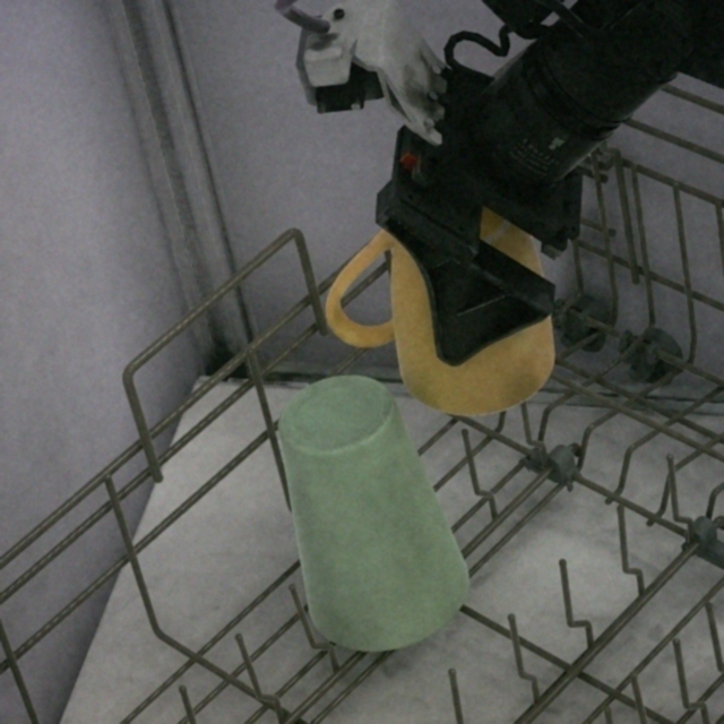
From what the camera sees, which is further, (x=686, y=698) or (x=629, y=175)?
(x=629, y=175)

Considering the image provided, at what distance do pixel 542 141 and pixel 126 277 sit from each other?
38.5 cm

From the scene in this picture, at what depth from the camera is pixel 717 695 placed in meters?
1.494

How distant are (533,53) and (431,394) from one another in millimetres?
200

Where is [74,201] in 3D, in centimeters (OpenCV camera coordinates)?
(-15.8, -8.8, 156.5)

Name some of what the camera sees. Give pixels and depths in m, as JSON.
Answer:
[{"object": "wire dish rack", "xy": [662, 355], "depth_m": 1.629}, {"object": "green cup", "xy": [382, 490], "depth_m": 1.438}]

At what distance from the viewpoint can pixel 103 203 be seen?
63.29 inches

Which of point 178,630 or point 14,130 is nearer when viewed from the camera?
point 14,130

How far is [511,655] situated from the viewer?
1535 mm

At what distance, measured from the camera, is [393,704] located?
152.4 cm

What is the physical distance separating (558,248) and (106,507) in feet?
0.913

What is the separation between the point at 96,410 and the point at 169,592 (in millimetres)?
111

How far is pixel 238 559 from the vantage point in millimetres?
1617

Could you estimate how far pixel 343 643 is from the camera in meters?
1.496

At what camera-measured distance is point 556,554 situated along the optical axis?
1.582 meters

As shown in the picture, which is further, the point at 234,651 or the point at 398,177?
the point at 234,651

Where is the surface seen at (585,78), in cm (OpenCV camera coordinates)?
(10.3, -13.1, 131.3)

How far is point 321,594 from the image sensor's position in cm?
148.5
